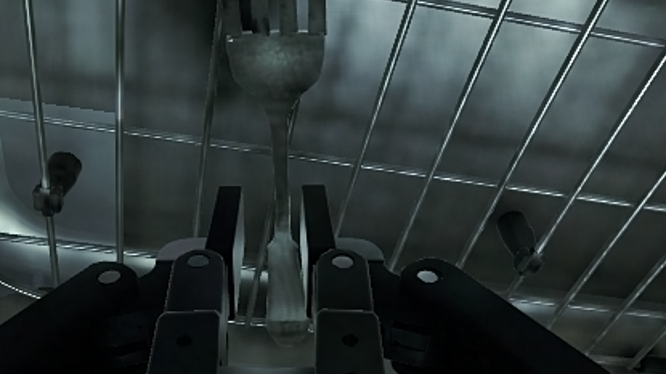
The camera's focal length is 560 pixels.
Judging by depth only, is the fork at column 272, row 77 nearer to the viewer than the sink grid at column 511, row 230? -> Yes.
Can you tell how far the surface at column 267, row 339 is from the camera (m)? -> 0.259
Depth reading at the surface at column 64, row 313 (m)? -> 0.107
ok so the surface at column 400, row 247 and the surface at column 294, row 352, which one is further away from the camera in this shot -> surface at column 294, row 352
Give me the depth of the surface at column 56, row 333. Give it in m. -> 0.103
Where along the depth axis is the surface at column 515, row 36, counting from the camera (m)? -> 0.201
